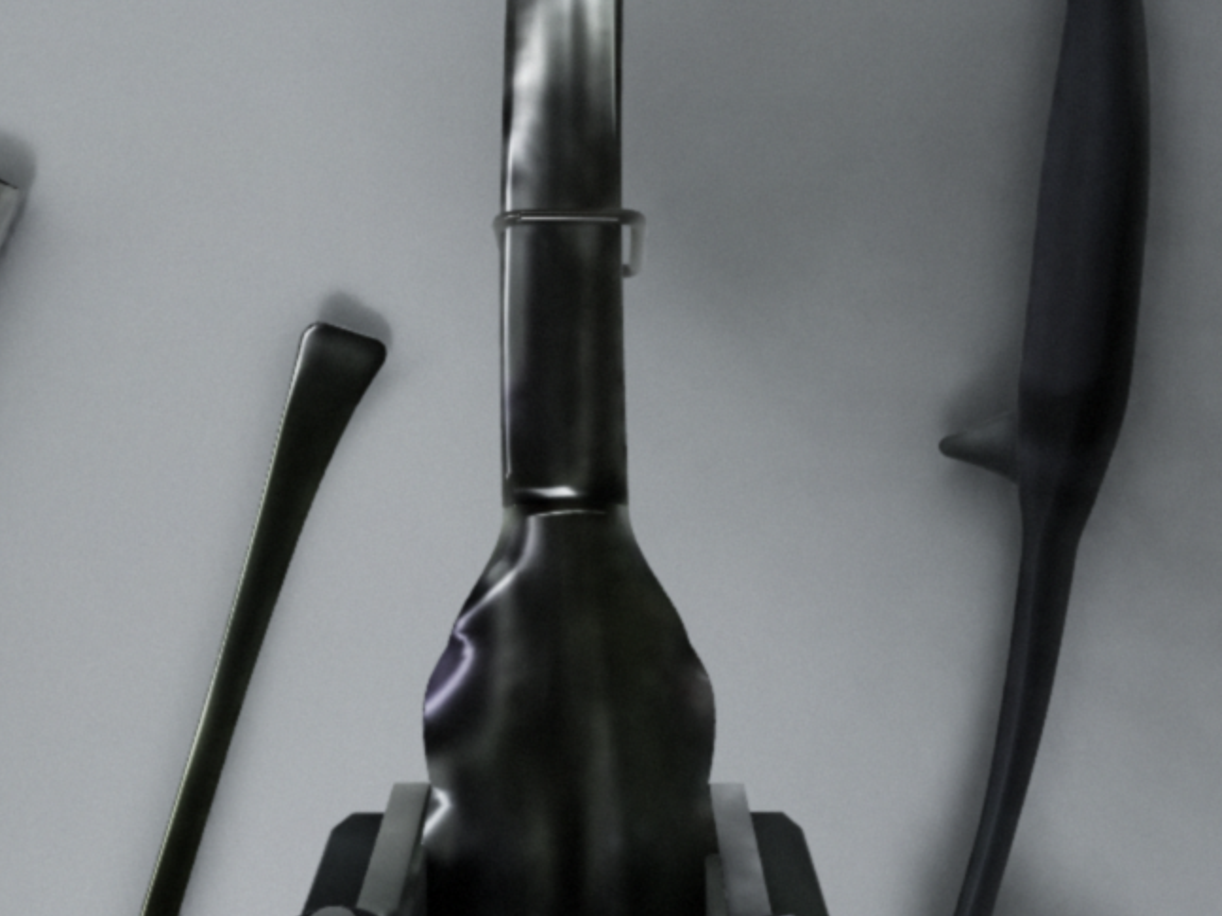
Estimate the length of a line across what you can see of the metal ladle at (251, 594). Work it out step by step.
True size ≈ 12.8 cm
Endpoints: (162, 837), (350, 329)
Size in the image = sqrt((350 - 162)^2 + (837 - 329)^2) = 542 px
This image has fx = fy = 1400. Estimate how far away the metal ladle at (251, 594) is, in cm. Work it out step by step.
Depth = focal length * true size / size in the image = 1400 * 12.8 / 542 = 33.1 cm
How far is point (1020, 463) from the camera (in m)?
0.298
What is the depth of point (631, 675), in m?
0.171
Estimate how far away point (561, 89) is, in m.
0.187
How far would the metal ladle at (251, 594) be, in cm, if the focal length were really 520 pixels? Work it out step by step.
Depth = focal length * true size / size in the image = 520 * 12.8 / 542 = 12.3 cm
